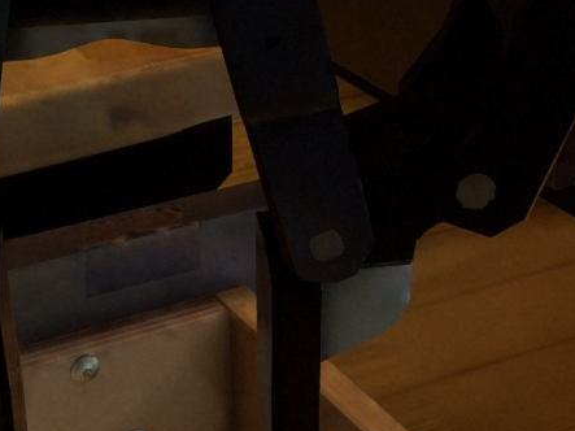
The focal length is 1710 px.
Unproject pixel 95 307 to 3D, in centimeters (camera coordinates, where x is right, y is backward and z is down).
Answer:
(-5.7, -50.0, 2.7)

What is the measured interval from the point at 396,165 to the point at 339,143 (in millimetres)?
12

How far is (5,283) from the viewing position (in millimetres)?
233

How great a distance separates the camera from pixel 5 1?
0.189 metres

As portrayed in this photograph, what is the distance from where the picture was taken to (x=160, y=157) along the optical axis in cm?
55.4

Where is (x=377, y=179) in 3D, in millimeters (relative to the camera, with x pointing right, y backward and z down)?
(11, -215, -4)

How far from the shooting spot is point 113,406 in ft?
1.644

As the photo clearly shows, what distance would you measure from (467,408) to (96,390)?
1246mm

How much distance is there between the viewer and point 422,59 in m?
0.229

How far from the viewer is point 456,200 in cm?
21.1

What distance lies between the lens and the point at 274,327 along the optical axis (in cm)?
22.0

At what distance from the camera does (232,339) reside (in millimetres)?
511

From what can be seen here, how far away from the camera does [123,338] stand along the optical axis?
0.496m

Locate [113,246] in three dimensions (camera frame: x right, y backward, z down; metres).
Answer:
(-0.051, -0.495, 0.009)
